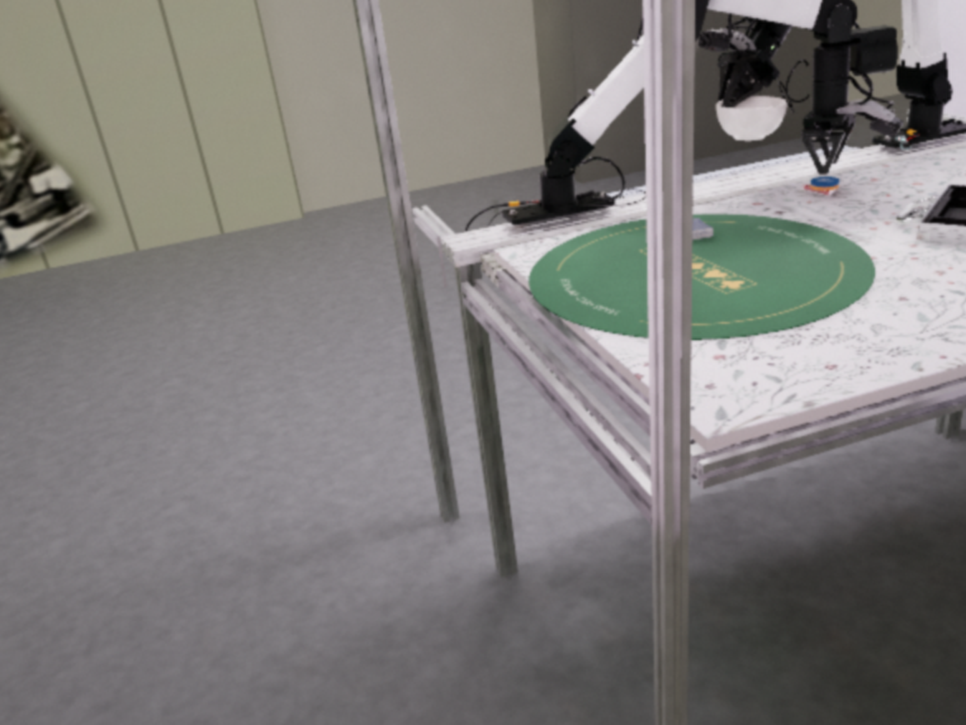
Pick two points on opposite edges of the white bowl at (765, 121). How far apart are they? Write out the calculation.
Actual size ≈ 10.7 cm
Edge pixels: (718, 118), (782, 118)
Apparent size = 782 - 718 = 64 px
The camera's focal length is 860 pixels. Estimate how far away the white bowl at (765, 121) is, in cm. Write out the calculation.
Depth = focal length × actual size / apparent size = 860 × 10.7 / 64 = 143.8 cm
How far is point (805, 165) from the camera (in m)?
1.710
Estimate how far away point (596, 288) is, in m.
1.259
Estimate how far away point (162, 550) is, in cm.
209.1
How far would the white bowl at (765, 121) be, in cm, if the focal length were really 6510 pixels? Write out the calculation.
Depth = focal length × actual size / apparent size = 6510 × 10.7 / 64 = 1088.4 cm
